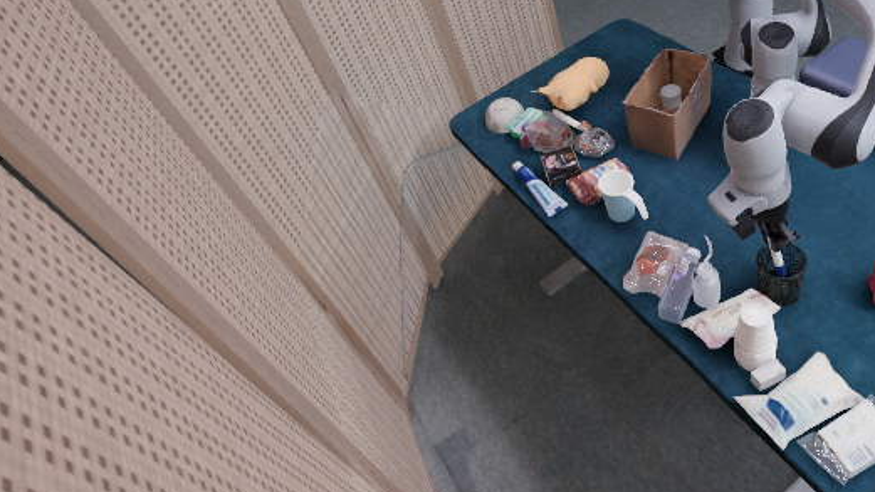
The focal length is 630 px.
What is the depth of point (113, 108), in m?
0.97
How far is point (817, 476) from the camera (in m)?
1.03
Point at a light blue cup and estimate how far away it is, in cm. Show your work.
Position in the image: (615, 180)
Endpoints: (613, 171), (629, 218)
Size in the image = √((629 - 613)² + (218 - 171)²) = 50 px
Real size ≈ 11.7 cm
Depth = focal length · real size / size in the image = 630 · 11.7 / 50 = 147.4 cm
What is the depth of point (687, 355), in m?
1.22
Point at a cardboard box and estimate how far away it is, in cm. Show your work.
Position in the image: (696, 73)
Endpoints: (640, 149), (695, 53)
Size in the image = √((695 - 640)² + (149 - 53)²) = 111 px
Real size ≈ 28.2 cm
Depth = focal length · real size / size in the image = 630 · 28.2 / 111 = 160.1 cm
